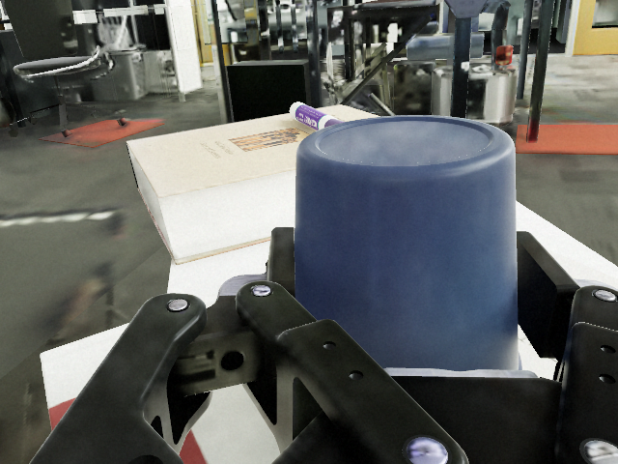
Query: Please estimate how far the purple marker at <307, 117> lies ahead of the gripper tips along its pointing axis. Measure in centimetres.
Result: approx. 33.7 cm
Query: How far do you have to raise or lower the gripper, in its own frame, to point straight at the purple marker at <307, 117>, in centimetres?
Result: down: 3.1 cm
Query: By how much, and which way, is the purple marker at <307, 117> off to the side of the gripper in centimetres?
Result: left: 2.9 cm
